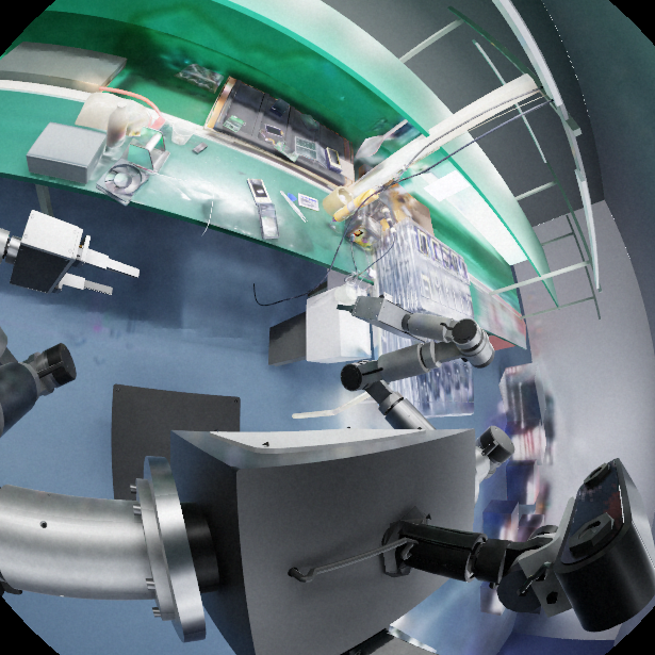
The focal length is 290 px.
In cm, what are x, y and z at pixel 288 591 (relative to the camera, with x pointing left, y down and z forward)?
(2.5, 16.1, 12.8)

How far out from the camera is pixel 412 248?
3.342ft

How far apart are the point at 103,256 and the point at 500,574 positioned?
1.707 ft

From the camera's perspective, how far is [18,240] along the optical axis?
8.34 inches

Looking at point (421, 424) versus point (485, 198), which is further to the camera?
point (485, 198)

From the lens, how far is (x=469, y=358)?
1.526 ft

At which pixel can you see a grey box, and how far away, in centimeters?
(83,146), 46.0 centimeters

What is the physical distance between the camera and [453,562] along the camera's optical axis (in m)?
0.144

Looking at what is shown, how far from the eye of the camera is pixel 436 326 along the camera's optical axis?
48.3 cm

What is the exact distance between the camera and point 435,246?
1.117 m

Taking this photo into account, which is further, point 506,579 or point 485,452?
point 485,452

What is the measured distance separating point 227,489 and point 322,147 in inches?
48.55

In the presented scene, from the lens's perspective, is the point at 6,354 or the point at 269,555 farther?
the point at 6,354

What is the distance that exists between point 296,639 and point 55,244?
1.414 ft

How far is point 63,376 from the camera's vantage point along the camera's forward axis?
313mm

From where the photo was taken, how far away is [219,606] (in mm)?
143

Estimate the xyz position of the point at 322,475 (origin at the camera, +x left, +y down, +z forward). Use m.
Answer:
(0.004, 0.091, 0.166)

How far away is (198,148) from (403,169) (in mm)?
635

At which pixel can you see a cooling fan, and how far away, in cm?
(133, 184), 60.3 cm

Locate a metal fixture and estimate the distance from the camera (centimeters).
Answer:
(149, 147), 58.4 centimeters
